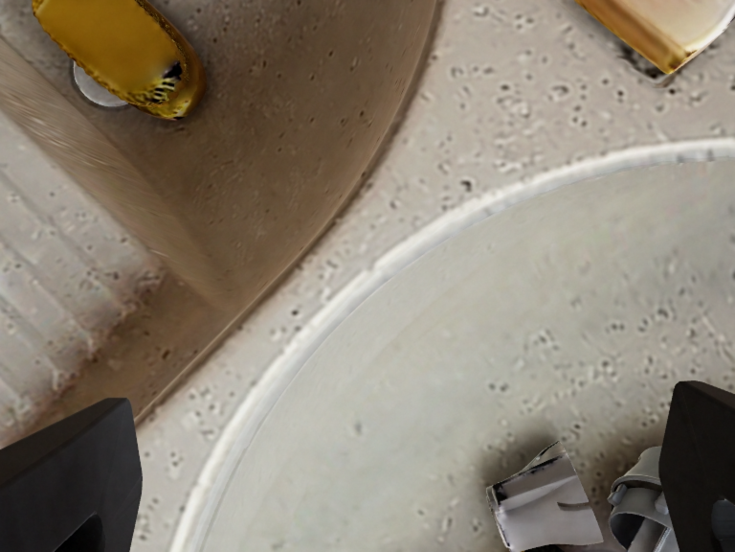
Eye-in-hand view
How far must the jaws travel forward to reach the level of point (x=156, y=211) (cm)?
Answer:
36.9 cm
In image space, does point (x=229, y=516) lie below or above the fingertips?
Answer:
below
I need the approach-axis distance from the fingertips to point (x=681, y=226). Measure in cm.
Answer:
29.2 cm
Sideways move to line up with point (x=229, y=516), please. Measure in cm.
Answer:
left 6.3 cm
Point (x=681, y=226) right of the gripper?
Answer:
yes
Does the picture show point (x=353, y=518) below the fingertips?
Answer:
yes
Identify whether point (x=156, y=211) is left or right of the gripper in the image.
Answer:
left
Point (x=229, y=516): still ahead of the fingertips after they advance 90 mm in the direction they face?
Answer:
yes
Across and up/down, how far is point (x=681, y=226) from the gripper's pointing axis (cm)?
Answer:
right 15.7 cm / down 9.4 cm
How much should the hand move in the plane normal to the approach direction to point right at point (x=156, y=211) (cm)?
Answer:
left 13.3 cm / down 11.5 cm
